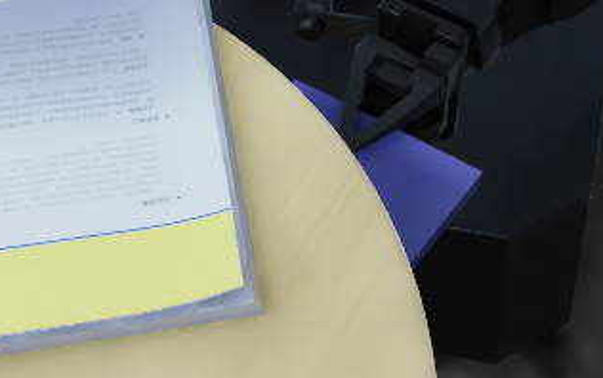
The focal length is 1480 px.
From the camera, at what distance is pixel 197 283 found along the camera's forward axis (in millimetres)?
661

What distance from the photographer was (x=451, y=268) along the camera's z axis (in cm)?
132.2

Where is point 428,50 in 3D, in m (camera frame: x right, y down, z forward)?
(0.084, -0.092, 0.987)

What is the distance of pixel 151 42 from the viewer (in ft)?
2.495

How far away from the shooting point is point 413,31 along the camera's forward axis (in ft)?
3.316

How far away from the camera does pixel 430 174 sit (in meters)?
0.967

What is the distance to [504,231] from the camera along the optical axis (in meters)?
1.271

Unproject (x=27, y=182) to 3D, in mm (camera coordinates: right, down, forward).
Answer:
(-132, -3, 703)

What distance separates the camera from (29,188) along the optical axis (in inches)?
27.61

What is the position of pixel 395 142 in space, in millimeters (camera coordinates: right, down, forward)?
(62, -31, 985)

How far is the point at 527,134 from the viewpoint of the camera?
4.372 ft

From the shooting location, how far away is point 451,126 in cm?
105.7
